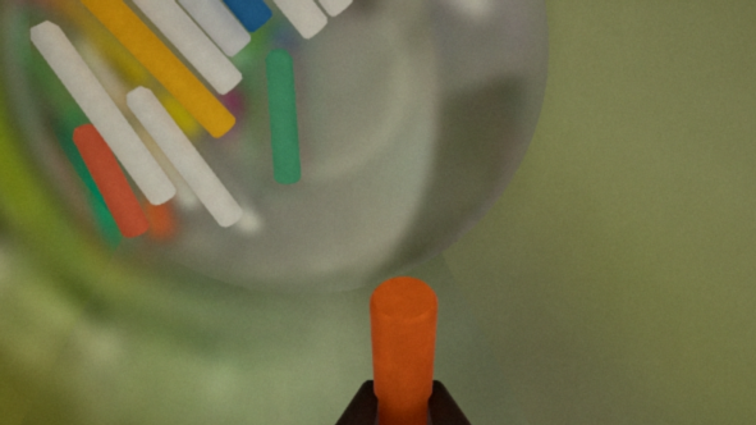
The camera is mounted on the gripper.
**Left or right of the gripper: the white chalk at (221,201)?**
left

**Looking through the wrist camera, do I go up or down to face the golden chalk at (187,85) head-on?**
up

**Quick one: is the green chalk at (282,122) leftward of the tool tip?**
Yep

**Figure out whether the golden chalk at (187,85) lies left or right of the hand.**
left

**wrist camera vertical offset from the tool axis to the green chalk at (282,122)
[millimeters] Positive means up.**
35

